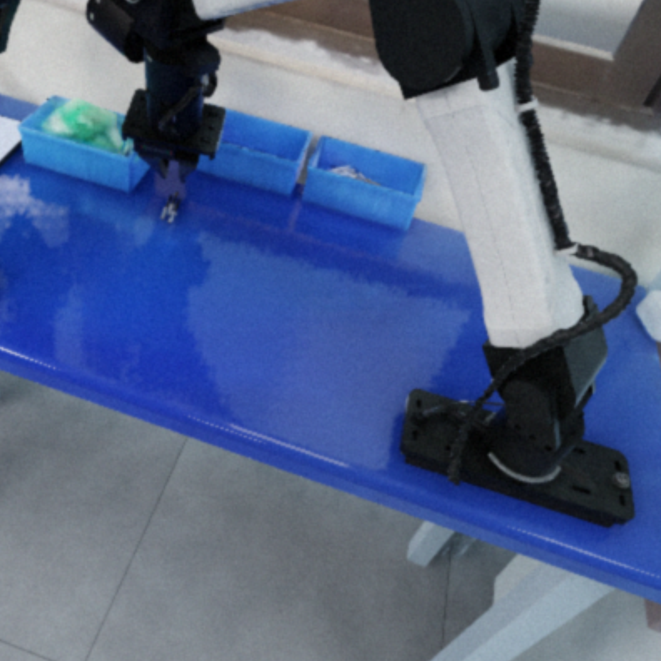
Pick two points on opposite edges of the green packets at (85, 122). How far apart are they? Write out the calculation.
Actual span ~ 8.4 cm
Edges: (51, 112), (118, 132)
Apparent span = sqrt((118 - 51)**2 + (132 - 112)**2) = 70 px
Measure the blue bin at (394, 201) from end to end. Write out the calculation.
Actual span ~ 14.0 cm
Edges: (307, 166), (420, 198)
Apparent span = sqrt((420 - 307)**2 + (198 - 166)**2) = 117 px
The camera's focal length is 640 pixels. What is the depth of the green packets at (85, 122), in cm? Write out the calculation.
Distance from the camera = focal length * actual span / apparent span = 640 * 8.4 / 70 = 76.8 cm
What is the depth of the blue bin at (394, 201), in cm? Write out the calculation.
Distance from the camera = focal length * actual span / apparent span = 640 * 14.0 / 117 = 76.6 cm
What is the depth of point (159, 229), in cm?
73.8
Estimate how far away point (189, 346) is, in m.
0.626
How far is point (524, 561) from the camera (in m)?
1.168
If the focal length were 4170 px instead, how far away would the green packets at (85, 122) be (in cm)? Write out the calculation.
Distance from the camera = focal length * actual span / apparent span = 4170 * 8.4 / 70 = 500.4 cm
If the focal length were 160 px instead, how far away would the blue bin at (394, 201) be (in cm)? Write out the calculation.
Distance from the camera = focal length * actual span / apparent span = 160 * 14.0 / 117 = 19.1 cm
